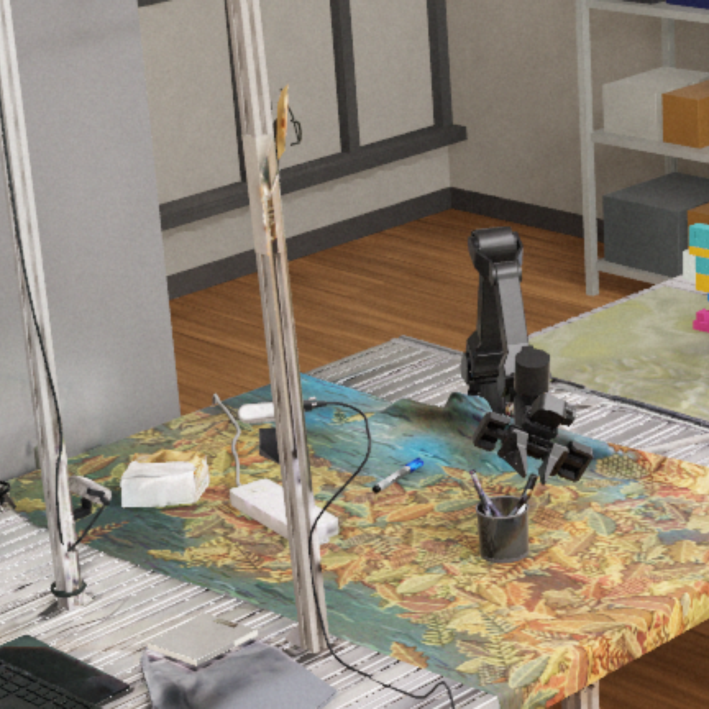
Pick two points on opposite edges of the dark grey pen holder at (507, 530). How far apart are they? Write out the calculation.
Actual size ≈ 7.9 cm
Edges: (477, 530), (528, 528)
Apparent size = √((528 - 477)² + (530 - 528)²) = 51 px
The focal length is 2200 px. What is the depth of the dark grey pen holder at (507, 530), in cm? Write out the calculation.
Distance = focal length × actual size / apparent size = 2200 × 7.9 / 51 = 340.8 cm
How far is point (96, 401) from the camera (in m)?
4.004
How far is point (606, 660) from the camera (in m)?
3.187
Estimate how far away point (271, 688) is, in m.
3.074
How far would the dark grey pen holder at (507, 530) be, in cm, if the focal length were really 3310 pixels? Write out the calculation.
Distance = focal length × actual size / apparent size = 3310 × 7.9 / 51 = 512.7 cm
